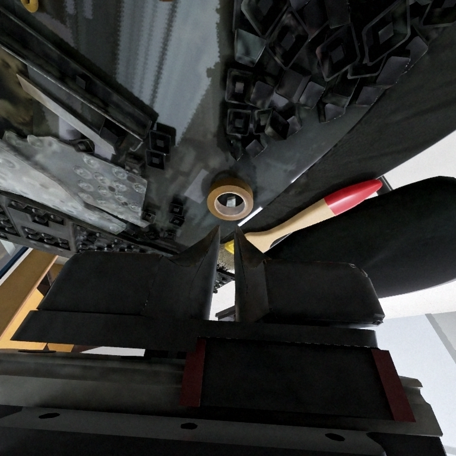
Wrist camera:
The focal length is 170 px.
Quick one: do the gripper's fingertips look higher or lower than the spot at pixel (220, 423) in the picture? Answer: higher
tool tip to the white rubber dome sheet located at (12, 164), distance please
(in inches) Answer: 8.8
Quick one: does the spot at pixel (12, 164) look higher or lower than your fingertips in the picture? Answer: higher
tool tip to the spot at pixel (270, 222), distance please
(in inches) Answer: 4.1
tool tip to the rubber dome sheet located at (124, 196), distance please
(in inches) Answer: 5.5
